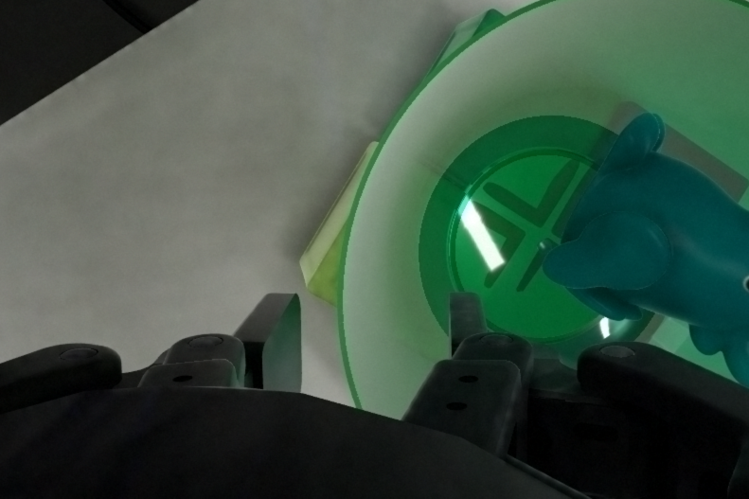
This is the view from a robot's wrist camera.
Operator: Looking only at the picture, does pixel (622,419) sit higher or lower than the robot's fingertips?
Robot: lower
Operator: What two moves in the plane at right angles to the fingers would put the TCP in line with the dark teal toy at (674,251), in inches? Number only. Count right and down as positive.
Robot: (3.1, -0.2)
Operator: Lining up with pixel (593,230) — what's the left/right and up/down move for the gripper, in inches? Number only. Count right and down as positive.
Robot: (2.3, -0.4)
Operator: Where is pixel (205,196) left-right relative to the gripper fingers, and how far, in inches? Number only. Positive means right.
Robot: -2.9
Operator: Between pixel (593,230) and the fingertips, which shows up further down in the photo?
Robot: the fingertips
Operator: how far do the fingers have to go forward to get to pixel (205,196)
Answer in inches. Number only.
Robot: 5.8
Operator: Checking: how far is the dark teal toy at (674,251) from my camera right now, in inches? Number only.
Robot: 9.7
